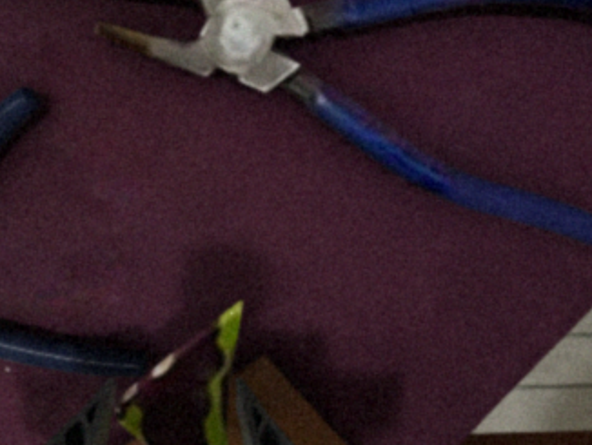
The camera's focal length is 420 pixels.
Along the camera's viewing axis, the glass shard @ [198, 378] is 12.5 centimeters out.
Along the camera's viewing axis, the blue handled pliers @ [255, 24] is 11.3 centimeters out.
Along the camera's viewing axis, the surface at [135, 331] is 16.3 centimeters out.
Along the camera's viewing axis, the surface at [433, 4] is 12.6 centimeters out.
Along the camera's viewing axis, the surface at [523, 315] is 20.3 centimeters out.
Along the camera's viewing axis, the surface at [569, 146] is 17.6 centimeters out.
